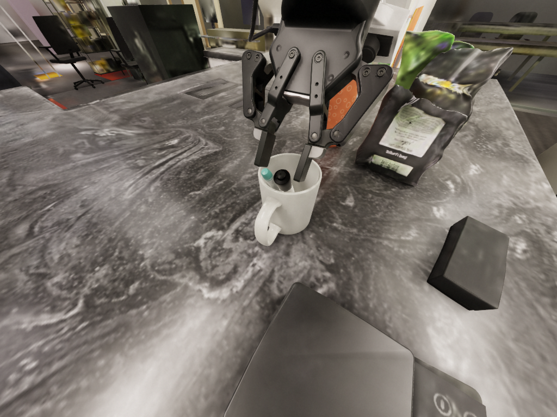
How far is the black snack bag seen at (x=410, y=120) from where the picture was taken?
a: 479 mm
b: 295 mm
b: 295 mm
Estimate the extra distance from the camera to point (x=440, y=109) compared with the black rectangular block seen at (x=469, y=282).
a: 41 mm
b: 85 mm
b: 85 mm
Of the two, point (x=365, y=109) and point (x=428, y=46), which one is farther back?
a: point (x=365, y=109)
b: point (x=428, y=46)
b: point (x=428, y=46)
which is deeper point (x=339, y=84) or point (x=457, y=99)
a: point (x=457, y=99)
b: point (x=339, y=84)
a: point (x=457, y=99)
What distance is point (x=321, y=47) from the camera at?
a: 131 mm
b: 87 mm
a: 131 mm
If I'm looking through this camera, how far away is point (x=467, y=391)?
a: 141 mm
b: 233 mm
a: 141 mm
